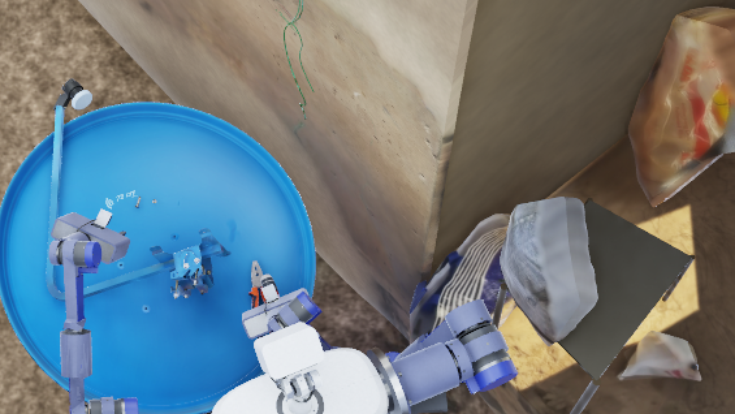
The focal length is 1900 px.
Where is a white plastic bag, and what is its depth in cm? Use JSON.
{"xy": [647, 353], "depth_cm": 486.6}
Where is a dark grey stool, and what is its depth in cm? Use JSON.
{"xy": [636, 289], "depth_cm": 454.4}
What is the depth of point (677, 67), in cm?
476.0
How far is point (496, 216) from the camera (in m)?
4.730
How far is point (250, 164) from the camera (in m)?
4.382
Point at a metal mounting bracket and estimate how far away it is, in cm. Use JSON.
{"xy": [200, 267], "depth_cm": 411.7}
